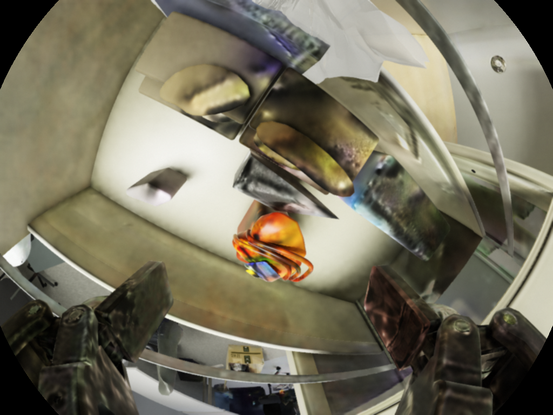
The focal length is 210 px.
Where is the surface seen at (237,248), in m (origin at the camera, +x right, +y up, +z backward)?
(-0.046, -0.048, -0.240)

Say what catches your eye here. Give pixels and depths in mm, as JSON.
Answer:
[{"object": "small box", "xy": [169, 183], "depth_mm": 240}, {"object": "dark case", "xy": [418, 221], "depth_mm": 257}, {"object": "dark wedge", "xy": [257, 181], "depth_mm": 223}]

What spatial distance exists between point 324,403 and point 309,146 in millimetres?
328

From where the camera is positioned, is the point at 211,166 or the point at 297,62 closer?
the point at 297,62

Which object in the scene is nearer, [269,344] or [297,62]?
[297,62]

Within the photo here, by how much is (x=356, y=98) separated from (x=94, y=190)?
16.80 inches

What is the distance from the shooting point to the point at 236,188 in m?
0.239

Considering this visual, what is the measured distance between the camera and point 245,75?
155mm

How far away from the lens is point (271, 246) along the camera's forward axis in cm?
20.5

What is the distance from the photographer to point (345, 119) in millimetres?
183

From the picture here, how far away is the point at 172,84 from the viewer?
0.459 ft

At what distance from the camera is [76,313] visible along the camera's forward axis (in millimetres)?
31

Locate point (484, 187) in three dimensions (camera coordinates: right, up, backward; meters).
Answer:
(0.293, 0.028, -0.185)

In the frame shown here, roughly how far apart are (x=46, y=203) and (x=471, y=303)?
3.722ft

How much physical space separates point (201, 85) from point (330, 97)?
118 mm

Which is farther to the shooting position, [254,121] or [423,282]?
[423,282]

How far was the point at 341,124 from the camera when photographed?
0.185 metres

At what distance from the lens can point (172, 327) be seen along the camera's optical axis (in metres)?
1.202
